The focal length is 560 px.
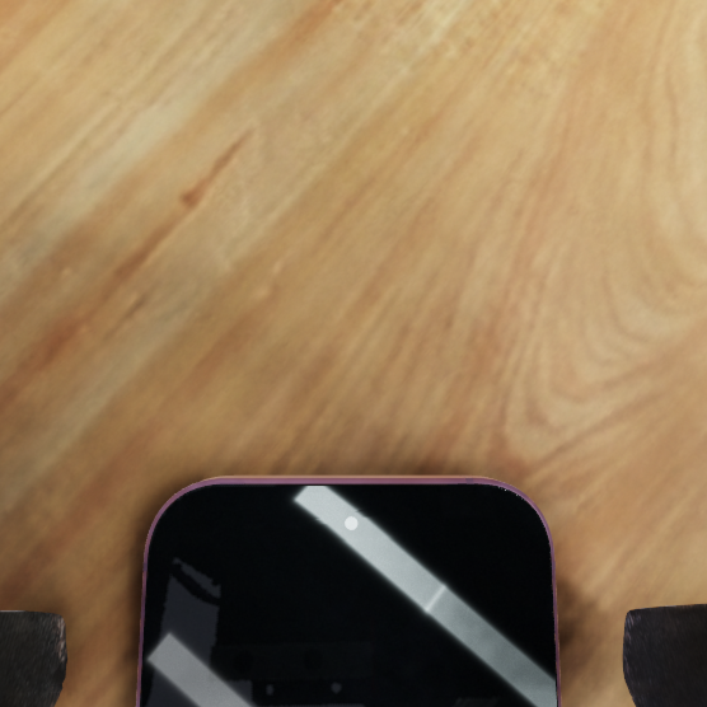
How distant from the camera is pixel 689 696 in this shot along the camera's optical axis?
0.246 ft

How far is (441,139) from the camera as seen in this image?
0.114 metres

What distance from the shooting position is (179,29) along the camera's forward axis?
117 millimetres

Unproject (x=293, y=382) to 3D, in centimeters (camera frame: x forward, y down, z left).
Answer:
(10.7, 0.6, 1.2)

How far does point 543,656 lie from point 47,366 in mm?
104

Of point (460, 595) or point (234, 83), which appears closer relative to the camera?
point (460, 595)

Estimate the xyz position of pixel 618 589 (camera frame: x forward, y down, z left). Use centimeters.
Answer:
(10.2, 4.3, -4.9)

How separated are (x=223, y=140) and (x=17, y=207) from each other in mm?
43

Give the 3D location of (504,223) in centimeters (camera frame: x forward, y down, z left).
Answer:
(11.2, -2.6, -3.0)

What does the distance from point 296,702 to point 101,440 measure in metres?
0.058

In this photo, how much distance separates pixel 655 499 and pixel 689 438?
0.045ft

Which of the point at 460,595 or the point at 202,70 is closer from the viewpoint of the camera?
the point at 460,595

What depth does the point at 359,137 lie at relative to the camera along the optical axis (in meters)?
0.114

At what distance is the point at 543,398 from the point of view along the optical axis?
10.7 cm

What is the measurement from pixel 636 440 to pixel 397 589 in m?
0.054

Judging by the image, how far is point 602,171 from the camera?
113mm

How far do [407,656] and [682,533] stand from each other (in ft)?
0.185

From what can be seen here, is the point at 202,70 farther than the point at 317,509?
Yes

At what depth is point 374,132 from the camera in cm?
11.4

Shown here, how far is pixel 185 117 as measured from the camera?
0.115m

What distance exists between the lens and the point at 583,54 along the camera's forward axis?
0.117 meters
